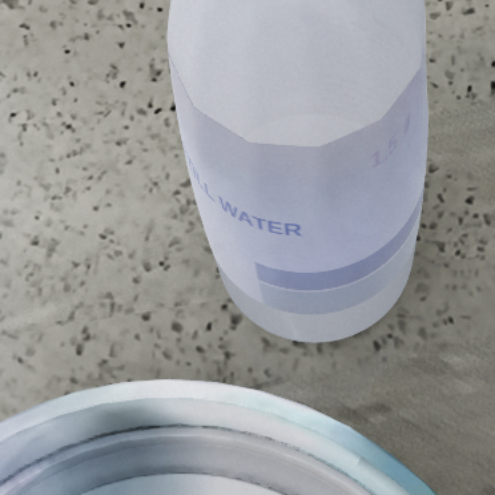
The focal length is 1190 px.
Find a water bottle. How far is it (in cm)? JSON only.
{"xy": [326, 242], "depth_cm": 32.5}
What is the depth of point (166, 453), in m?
0.367
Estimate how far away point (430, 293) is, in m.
0.431
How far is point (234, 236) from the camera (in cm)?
33.8
